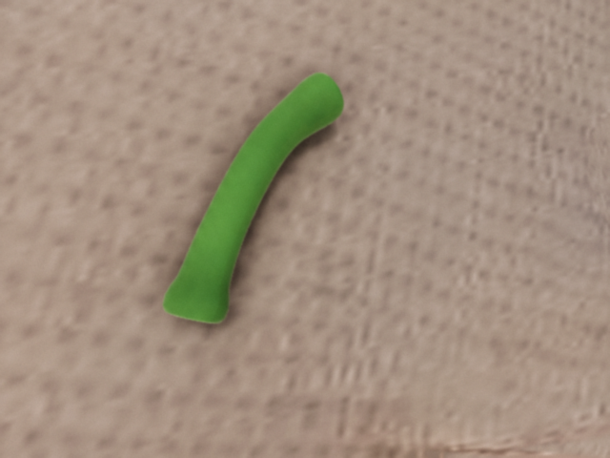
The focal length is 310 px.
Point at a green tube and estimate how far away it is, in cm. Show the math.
Position in the image: (214, 234)
Opposite edges: (184, 318), (323, 73)
Apparent size = √((323 - 184)² + (318 - 73)²) = 282 px
Real size ≈ 7.6 cm
Depth = focal length × real size / apparent size = 310 × 7.6 / 282 = 8.4 cm
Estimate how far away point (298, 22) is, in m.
0.108
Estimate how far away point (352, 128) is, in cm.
10.7
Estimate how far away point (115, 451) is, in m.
0.078
